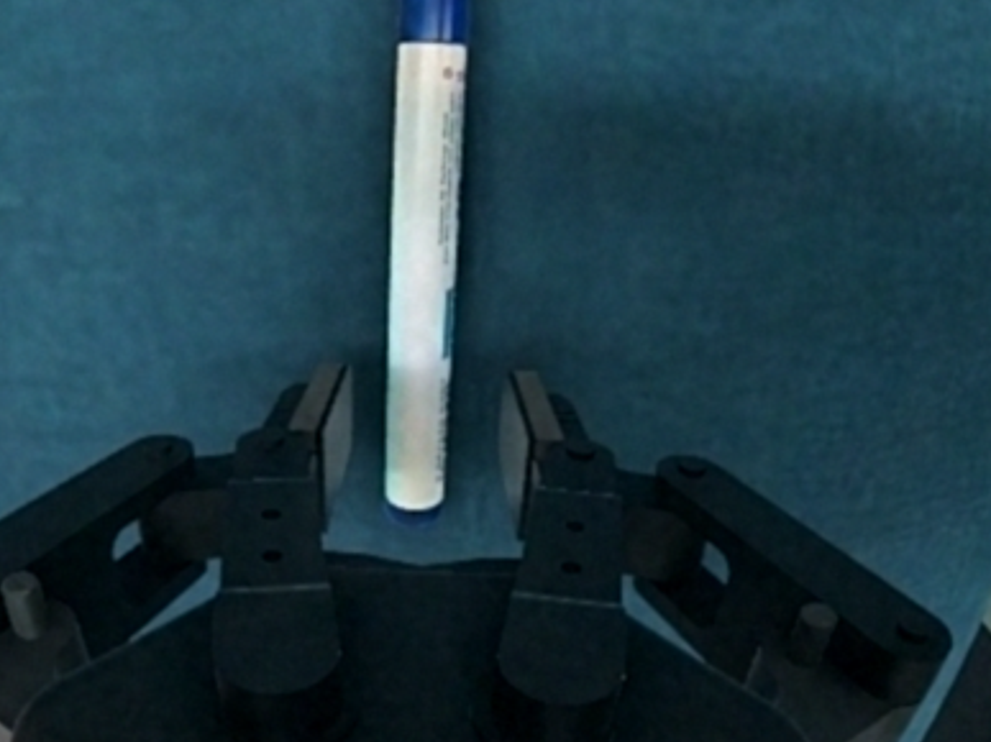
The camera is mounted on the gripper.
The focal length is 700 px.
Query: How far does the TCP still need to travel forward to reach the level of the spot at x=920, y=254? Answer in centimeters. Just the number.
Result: 1.6
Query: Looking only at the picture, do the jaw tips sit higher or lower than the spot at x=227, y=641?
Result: higher
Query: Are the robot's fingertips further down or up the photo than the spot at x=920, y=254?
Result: down
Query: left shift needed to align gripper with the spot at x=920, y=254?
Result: no
